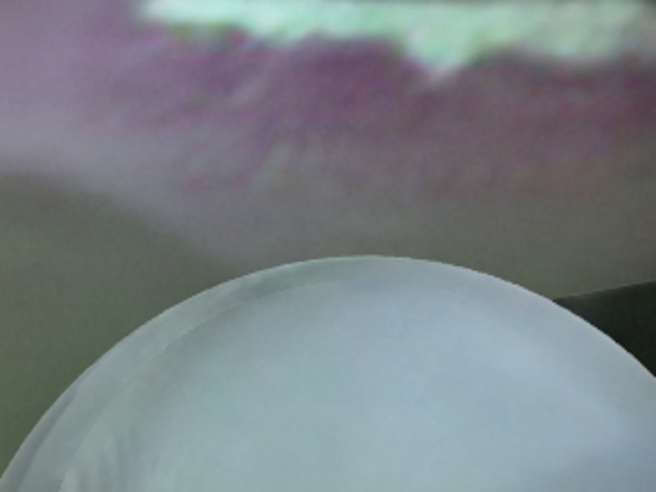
From where this photo was taken, how far away is the point at (501, 490)?
(a) 8.9 cm
(b) 3.0 cm
(c) 4.3 cm
(d) 6.2 cm
Answer:
a
For the point at (418, 165) and the point at (138, 459), which is farther from the camera?
(a) the point at (418, 165)
(b) the point at (138, 459)
Answer:
a
what depth is the point at (415, 384) at
(a) 17.7 cm
(b) 9.3 cm
Answer:
b
What depth would a depth sensor at the camera report for the point at (165, 486)?
(a) 2.7 cm
(b) 9.1 cm
(c) 5.0 cm
(d) 16.6 cm
Answer:
b
